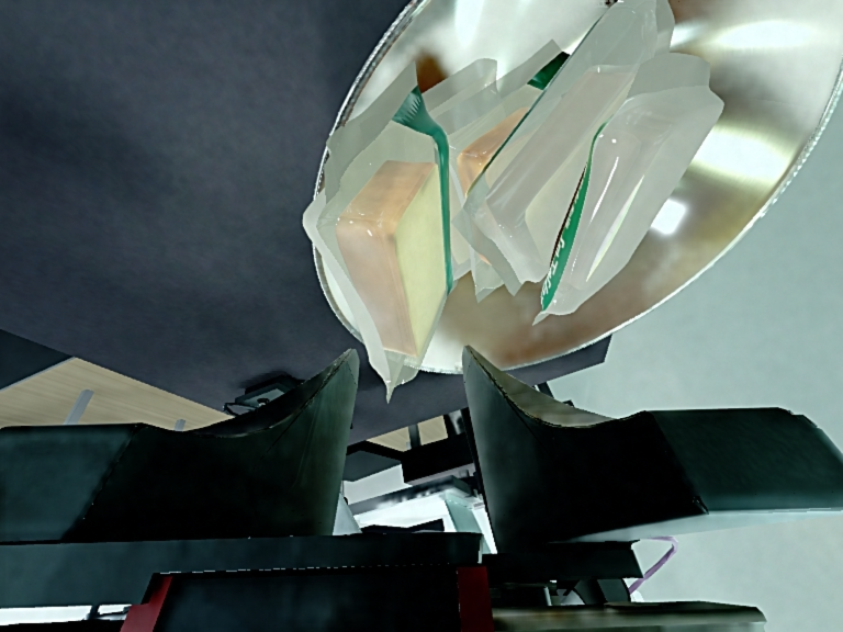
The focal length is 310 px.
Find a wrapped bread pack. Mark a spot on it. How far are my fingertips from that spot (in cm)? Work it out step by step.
Where the fingertips would meet: pixel (408, 344), depth ≈ 14.5 cm
Wrapped bread pack: pixel (366, 192), depth ≈ 11.6 cm
Ahead = object depth − fingertip depth = 11.6 − 14.5 = -2.9 cm
Right of the fingertips ≈ -1.5 cm
Down from the fingertips ≈ -6.0 cm
Total distance = √(ahead² + right² + down²) = √((-2.9)² + (-1.5)² + (-6.0)²) = 6.8 cm
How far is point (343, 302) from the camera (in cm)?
20.4
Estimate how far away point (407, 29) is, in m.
0.130
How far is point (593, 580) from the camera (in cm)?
39.2
